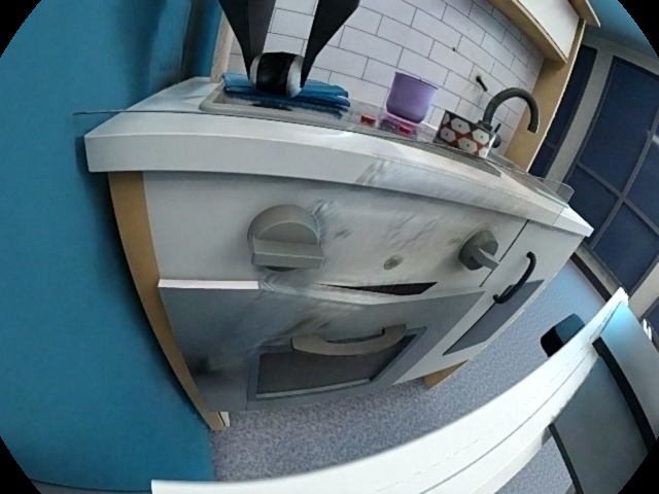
Straight-line distance, the patterned bowl @ x=481, y=142 to pixel x=285, y=465: 69.7 cm.
The distance of the oven knob @ x=273, y=246 from pixel x=528, y=31 is about 59.5 cm.
The purple cup @ x=412, y=102 and the toy oven door @ x=331, y=350 sit about 25.3 cm from each other.
The purple cup @ x=412, y=102 is at a depth of 22.9 cm.
The range from the camera to the patterned bowl @ x=481, y=142 is 21.9 cm.
